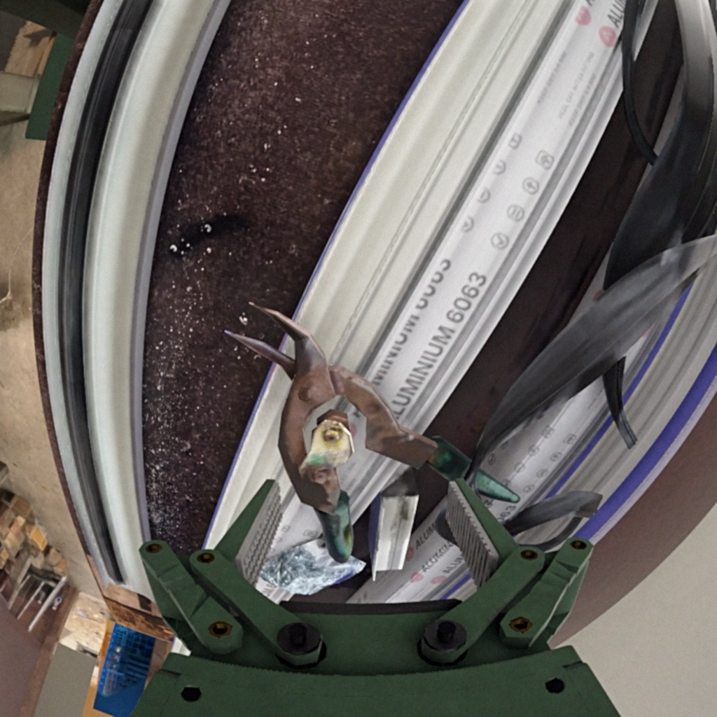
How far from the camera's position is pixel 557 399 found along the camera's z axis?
0.19m

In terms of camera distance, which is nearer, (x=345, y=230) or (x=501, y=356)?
(x=345, y=230)

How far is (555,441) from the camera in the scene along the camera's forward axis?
0.26m

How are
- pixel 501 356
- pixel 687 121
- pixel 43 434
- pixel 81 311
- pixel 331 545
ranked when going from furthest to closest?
pixel 43 434
pixel 501 356
pixel 331 545
pixel 81 311
pixel 687 121

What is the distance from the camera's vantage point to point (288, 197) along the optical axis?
0.716ft

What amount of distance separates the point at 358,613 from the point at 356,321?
0.15 m

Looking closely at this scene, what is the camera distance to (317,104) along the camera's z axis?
0.19m

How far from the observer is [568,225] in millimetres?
236

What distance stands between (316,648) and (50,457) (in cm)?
201.9

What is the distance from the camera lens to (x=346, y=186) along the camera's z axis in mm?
218

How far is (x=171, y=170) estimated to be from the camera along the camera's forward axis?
0.20 metres

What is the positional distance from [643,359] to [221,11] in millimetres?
399

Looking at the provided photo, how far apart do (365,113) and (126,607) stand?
0.79 metres

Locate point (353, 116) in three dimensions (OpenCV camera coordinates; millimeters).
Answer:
(-3, -154, 198)

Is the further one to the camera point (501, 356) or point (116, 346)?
point (501, 356)

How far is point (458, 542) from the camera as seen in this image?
148 millimetres

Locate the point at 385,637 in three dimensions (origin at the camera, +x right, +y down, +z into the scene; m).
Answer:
(0.007, 0.071, 0.074)
